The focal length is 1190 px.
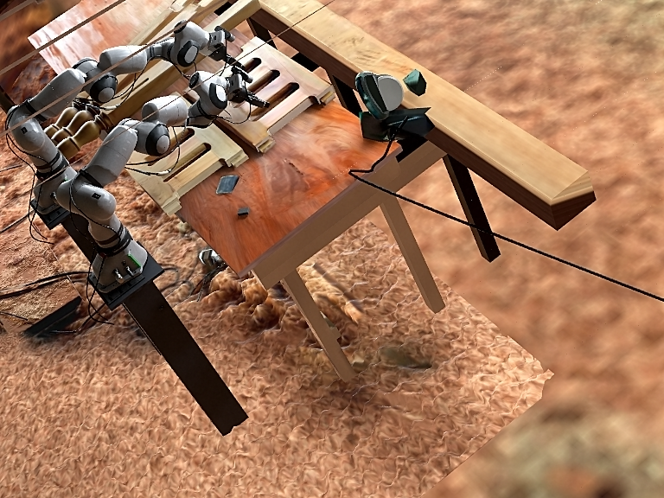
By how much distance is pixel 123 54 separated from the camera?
15.224 feet

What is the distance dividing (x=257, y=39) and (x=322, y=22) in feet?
0.982

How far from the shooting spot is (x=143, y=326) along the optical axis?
176.16 inches

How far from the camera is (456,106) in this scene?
436.4 centimetres

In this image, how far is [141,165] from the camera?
4794 mm

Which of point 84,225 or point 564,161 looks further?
point 84,225

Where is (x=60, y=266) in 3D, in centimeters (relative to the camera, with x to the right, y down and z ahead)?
(-138.4, 9.0, 608.0)

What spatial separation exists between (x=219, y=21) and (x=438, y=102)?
1285 millimetres

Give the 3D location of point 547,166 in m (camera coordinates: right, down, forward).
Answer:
(0.722, -0.276, 3.996)

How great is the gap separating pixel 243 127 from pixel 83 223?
78.4 cm

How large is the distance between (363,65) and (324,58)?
312 millimetres

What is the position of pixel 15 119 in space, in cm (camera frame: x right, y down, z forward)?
(-122.0, -49.8, 459.7)

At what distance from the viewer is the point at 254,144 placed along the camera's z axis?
4614 mm

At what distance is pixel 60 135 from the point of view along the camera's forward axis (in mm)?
5068

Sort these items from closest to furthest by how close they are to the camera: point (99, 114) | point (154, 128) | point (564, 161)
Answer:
point (564, 161), point (154, 128), point (99, 114)

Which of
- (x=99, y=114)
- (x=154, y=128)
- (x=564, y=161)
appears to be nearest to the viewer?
(x=564, y=161)

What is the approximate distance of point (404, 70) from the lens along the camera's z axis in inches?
181.72

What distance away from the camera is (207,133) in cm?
478.1

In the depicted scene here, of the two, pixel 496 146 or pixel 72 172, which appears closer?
pixel 496 146

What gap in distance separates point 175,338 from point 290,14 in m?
1.524

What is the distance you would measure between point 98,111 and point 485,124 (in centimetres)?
180.1

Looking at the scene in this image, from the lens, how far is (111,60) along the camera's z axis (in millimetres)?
4617

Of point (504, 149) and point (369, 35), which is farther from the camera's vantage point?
point (369, 35)
